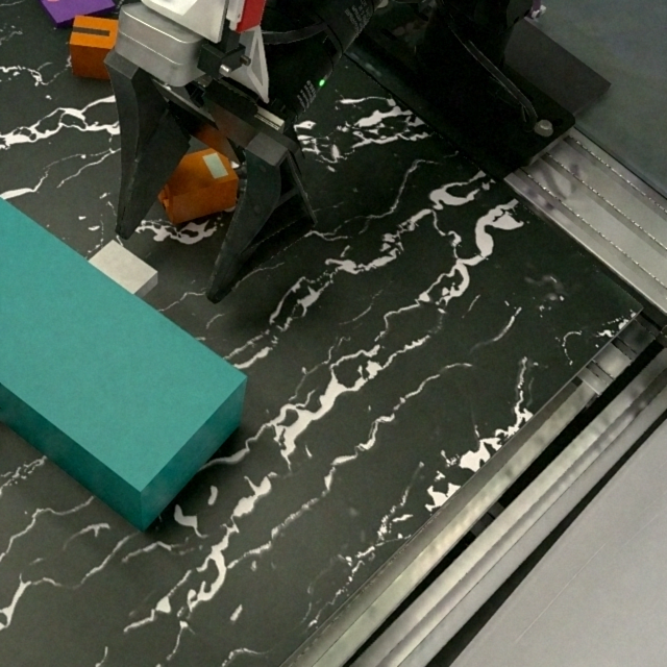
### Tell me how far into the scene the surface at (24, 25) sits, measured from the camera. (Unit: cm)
It's 70.2 cm away.

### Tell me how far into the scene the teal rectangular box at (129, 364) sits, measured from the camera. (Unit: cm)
It's 50.1 cm away.

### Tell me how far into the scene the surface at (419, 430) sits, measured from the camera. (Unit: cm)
It's 57.8 cm away.

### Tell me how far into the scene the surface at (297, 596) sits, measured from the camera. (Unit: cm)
It's 51.3 cm away.

